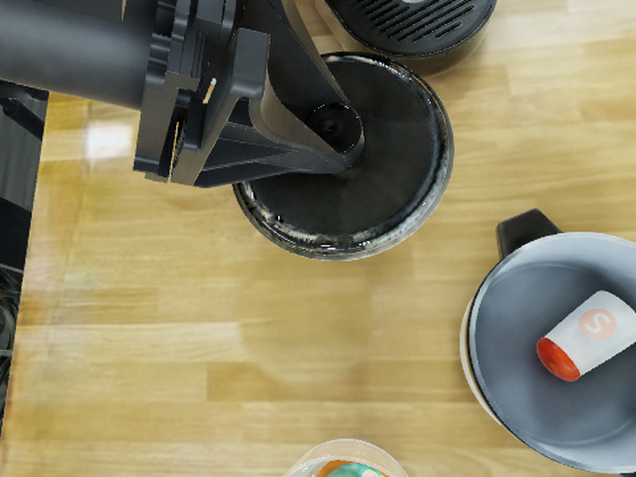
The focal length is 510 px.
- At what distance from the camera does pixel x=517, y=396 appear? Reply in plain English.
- Approximately 12.9 in.
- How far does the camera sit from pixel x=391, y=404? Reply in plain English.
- The camera is 13.3 in from pixel x=391, y=404.
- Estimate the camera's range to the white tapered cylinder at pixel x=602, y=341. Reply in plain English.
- I'd estimate 11.9 in.
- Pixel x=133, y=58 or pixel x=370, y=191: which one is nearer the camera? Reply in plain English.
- It looks like pixel x=133, y=58 is nearer.
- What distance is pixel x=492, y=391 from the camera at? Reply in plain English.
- Its depth is about 13.0 in.
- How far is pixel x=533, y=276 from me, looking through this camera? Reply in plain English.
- Its depth is about 13.6 in.
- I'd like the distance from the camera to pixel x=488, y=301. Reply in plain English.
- Its depth is about 13.6 in.
